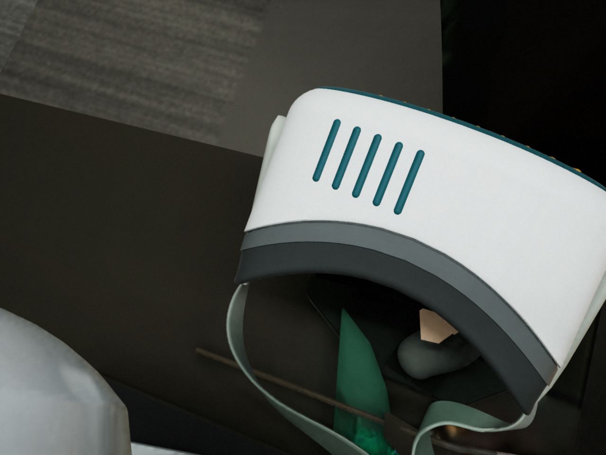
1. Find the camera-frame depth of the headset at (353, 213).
0.321 meters
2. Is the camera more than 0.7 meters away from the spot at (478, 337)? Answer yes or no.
no
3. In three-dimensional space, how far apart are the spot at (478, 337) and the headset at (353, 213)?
0.084 meters
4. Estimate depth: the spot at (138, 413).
0.457 meters
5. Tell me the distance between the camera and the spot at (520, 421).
0.365 meters
